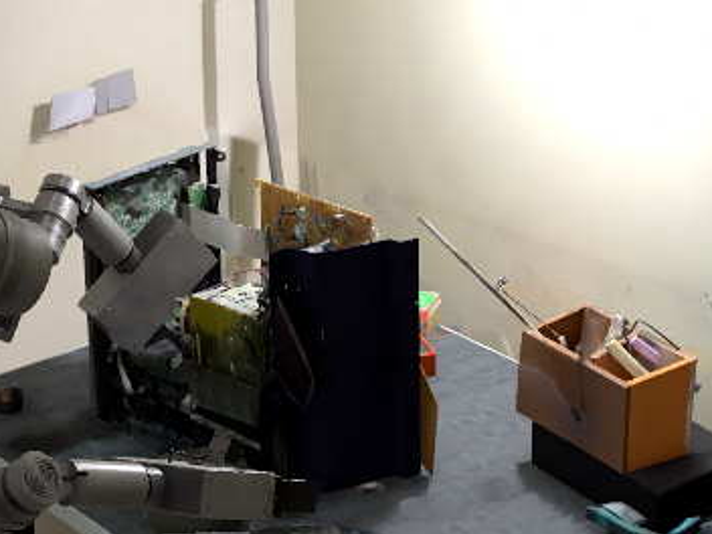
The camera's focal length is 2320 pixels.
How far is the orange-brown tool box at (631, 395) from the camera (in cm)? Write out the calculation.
Real span ~ 21.9 cm
Edges: (522, 332), (691, 431)
Span in the image = sqrt((691 - 522)**2 + (431 - 332)**2) = 196 px
Distance from the camera = focal length * real span / span in the image = 2320 * 21.9 / 196 = 259.2 cm
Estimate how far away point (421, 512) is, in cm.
259.4
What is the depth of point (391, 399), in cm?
261.1
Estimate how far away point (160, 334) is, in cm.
274.2
